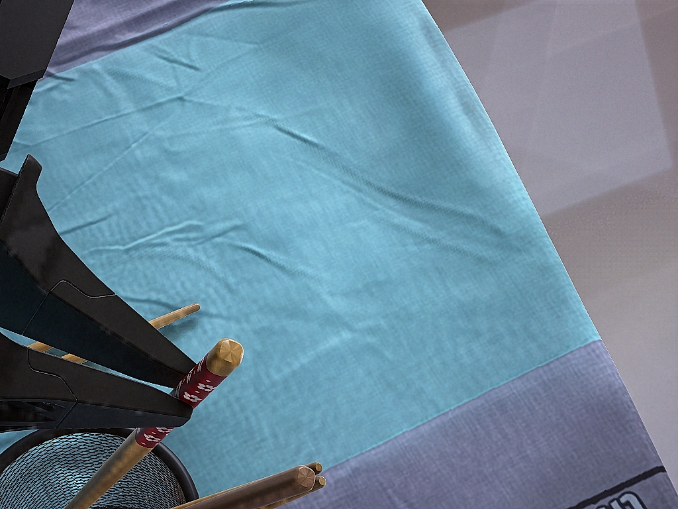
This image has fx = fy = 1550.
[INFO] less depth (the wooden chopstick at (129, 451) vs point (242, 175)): the wooden chopstick at (129, 451)
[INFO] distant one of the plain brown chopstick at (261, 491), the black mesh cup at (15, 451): the black mesh cup
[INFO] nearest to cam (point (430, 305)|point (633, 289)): point (430, 305)
